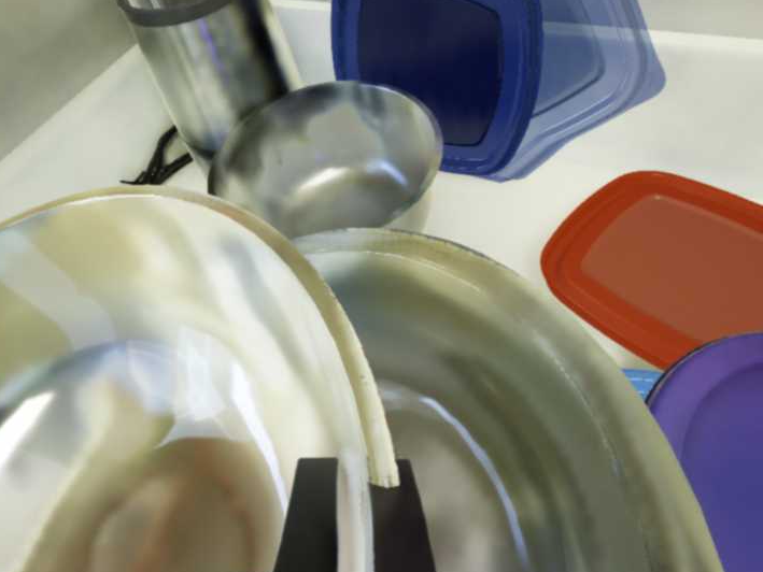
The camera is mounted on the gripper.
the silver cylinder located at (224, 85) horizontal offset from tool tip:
4 inches to the left
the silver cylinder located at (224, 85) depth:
14 inches
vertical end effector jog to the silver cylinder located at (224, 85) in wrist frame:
6 inches up
